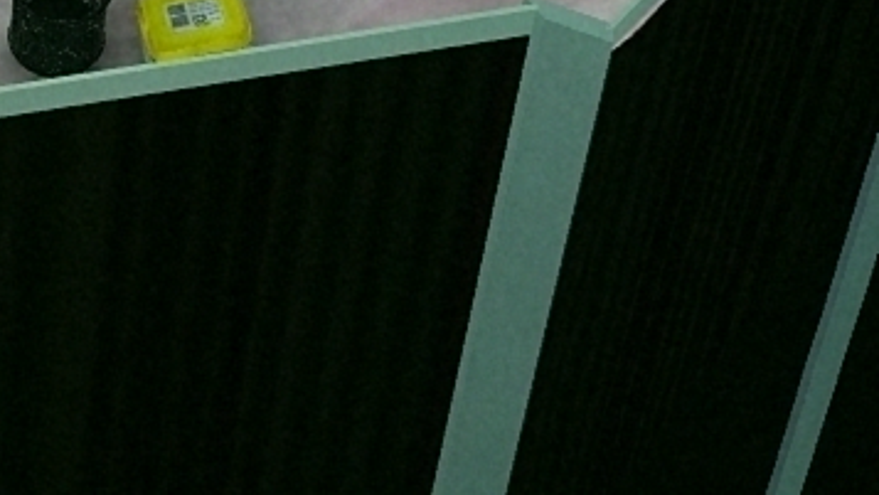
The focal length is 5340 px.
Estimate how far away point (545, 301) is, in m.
3.66
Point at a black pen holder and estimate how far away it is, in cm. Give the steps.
Location: (75, 30)
Opposite edges: (12, 7), (105, 7)
Size in pixels = 105 − 12 = 93 px
True size ≈ 8.1 cm
Depth = focal length × true size ÷ size in pixels = 5340 × 8.1 ÷ 93 = 465.1 cm
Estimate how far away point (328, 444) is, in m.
3.86
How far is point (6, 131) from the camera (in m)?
3.39
